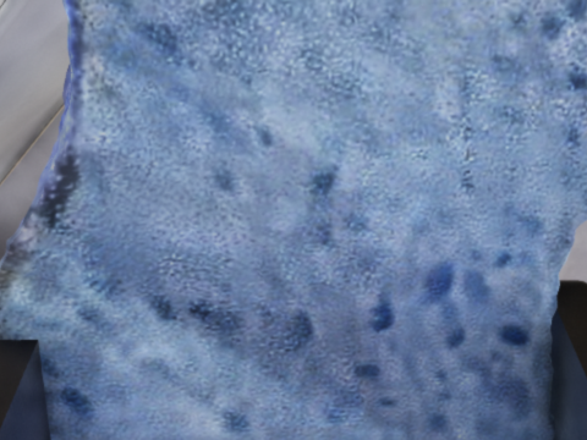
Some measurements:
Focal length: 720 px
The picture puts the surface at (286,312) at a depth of 8.0 cm.
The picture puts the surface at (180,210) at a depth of 7.6 cm.
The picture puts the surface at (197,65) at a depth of 6.9 cm.
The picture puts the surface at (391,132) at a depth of 7.3 cm.
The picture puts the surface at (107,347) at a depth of 8.1 cm.
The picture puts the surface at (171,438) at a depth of 8.4 cm.
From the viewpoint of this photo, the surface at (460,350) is 8.2 cm away.
